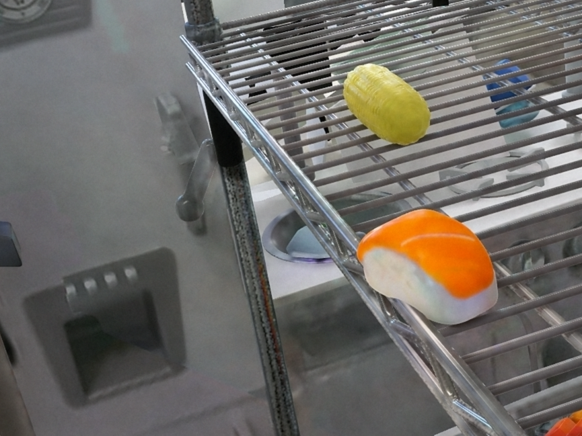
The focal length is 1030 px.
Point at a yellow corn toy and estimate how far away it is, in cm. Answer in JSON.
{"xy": [390, 97], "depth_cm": 53.0}
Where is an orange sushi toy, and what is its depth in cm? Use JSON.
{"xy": [441, 267], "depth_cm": 36.1}
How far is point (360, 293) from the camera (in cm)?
44.2
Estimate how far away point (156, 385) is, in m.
0.973
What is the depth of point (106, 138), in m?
0.879
